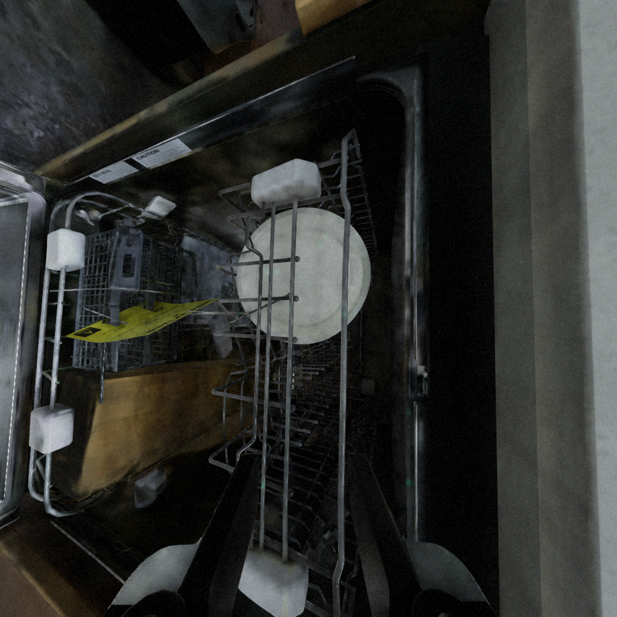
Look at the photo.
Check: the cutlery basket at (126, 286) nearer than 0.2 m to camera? No
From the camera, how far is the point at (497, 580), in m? It's roughly 0.141 m from the lens.
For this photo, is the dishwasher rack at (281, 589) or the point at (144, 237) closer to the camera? The dishwasher rack at (281, 589) is nearer the lens.
